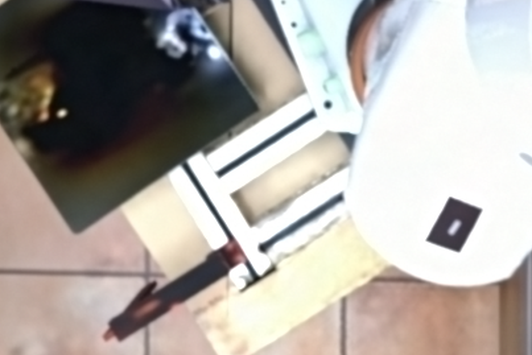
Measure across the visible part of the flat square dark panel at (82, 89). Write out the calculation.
Actual span ≈ 20.1 cm
Endpoints: (9, 139), (197, 12)
Span in the image = √((197 - 9)² + (139 - 12)²) = 227 px
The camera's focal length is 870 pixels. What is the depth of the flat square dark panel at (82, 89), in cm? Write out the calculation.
Distance = focal length · actual span / span in the image = 870 · 20.1 / 227 = 77.0 cm
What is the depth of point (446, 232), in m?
0.401
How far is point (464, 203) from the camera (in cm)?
39.6
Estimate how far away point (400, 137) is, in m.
0.412
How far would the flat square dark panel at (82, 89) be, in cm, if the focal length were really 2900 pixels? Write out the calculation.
Distance = focal length · actual span / span in the image = 2900 · 20.1 / 227 = 256.8 cm
